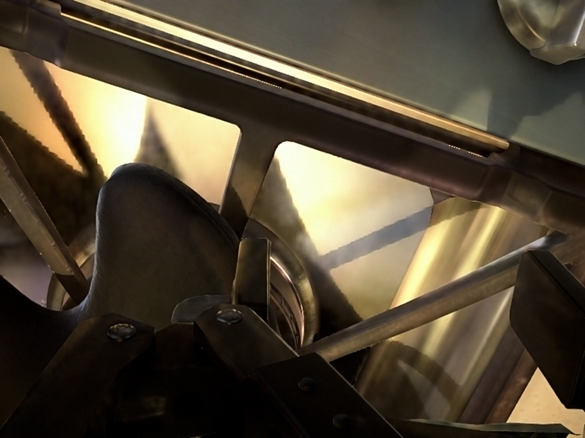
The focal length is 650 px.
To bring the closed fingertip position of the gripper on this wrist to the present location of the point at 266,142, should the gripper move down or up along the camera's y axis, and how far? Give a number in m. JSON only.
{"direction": "up", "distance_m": 0.040}

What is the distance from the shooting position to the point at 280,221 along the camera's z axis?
1.034 feet

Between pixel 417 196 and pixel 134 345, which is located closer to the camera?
pixel 134 345

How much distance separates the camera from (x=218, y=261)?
20.7 centimetres

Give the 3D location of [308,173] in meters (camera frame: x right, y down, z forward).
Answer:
(0.008, -0.021, 0.306)

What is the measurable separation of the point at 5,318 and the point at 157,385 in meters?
0.128

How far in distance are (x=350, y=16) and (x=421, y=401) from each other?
0.211 meters

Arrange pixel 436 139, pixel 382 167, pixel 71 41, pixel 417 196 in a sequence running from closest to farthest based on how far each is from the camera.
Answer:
pixel 71 41
pixel 382 167
pixel 436 139
pixel 417 196

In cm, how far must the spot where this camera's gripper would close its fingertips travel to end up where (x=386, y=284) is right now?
16.3

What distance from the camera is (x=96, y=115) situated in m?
0.290

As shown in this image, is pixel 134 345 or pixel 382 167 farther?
pixel 382 167

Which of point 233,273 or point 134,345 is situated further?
point 233,273

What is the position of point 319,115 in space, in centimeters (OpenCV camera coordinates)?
(0.9, -3.5, 22.4)

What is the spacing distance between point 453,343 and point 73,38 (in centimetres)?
22.8

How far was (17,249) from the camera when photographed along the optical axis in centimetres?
31.5

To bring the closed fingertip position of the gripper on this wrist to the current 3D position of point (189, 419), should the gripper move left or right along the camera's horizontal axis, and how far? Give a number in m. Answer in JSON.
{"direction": "left", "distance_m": 0.043}

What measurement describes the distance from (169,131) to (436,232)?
0.137m

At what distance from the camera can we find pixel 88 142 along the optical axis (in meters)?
0.295

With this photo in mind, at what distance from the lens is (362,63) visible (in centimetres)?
22.8

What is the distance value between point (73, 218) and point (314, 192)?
11.5cm

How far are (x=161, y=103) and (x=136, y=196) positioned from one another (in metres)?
0.105

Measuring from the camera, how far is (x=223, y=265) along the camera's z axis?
0.683ft

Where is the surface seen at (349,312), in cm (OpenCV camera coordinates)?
(2.9, 4.8, 33.8)

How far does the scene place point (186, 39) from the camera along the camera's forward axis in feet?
0.768

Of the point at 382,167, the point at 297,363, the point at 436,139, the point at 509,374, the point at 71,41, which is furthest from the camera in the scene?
the point at 509,374

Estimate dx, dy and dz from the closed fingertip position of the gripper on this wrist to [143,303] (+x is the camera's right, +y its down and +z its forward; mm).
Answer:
(-72, 13, 33)

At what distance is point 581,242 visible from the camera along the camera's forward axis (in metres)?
0.249
